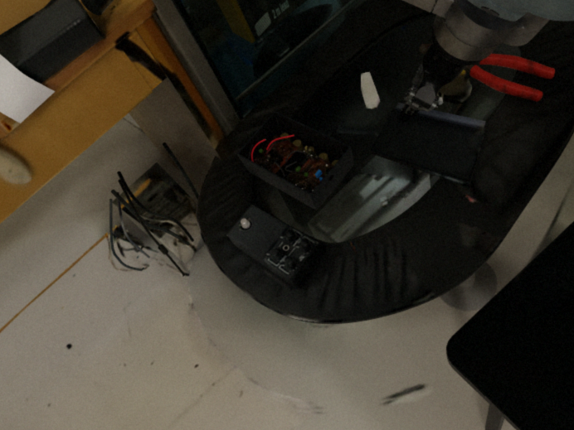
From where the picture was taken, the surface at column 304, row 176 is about 752 mm away.
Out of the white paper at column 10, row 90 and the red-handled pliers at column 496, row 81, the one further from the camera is the red-handled pliers.
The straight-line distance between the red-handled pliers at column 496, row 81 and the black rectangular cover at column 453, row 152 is 127 mm.
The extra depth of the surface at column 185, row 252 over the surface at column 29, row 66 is 739 mm.
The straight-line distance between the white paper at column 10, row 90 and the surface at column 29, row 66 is 35 mm.
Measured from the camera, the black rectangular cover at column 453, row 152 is 722 mm away.
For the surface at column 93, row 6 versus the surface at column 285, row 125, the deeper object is the surface at column 285, row 125.
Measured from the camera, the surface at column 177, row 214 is 1216 mm away.
